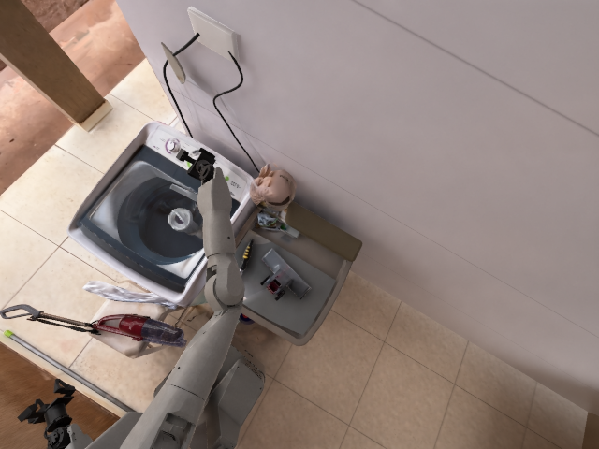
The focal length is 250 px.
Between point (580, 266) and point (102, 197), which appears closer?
point (580, 266)

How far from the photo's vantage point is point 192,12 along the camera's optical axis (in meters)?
0.59

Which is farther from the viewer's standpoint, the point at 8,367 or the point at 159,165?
the point at 8,367

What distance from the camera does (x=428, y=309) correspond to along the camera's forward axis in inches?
71.88

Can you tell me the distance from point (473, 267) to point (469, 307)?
54.3 centimetres

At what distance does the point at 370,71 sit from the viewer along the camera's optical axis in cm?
50.2

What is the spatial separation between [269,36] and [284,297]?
910mm

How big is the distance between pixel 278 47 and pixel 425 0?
31.7cm

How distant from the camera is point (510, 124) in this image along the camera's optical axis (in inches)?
17.75

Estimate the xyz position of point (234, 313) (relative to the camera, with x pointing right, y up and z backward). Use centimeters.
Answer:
(-20.2, -27.7, -76.6)

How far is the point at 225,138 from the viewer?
1129mm

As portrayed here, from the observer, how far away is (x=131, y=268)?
1049mm

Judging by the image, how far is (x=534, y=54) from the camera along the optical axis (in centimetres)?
35.4

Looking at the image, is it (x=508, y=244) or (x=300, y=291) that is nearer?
(x=508, y=244)

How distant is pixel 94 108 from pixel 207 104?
1800mm

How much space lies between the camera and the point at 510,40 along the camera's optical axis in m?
0.35

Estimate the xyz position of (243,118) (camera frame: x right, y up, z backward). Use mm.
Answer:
(-203, 386, -898)
